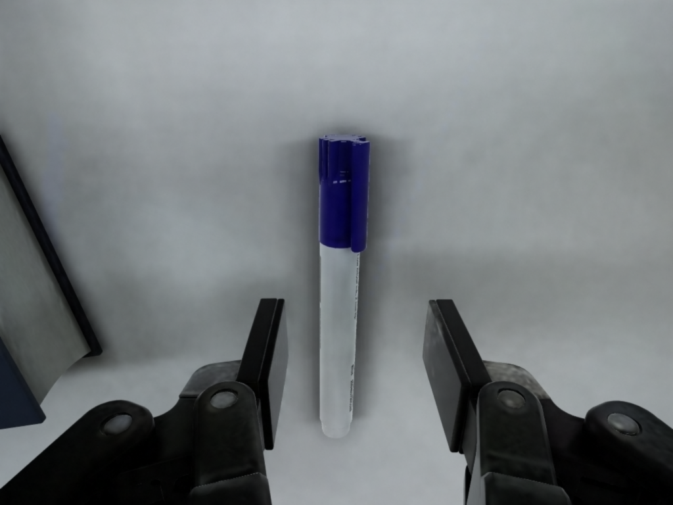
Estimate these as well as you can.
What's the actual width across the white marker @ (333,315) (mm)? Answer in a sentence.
Width-wise, the white marker @ (333,315) comes in at 14 mm.
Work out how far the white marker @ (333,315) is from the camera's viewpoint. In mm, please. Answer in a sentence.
The white marker @ (333,315) sits 167 mm from the camera.
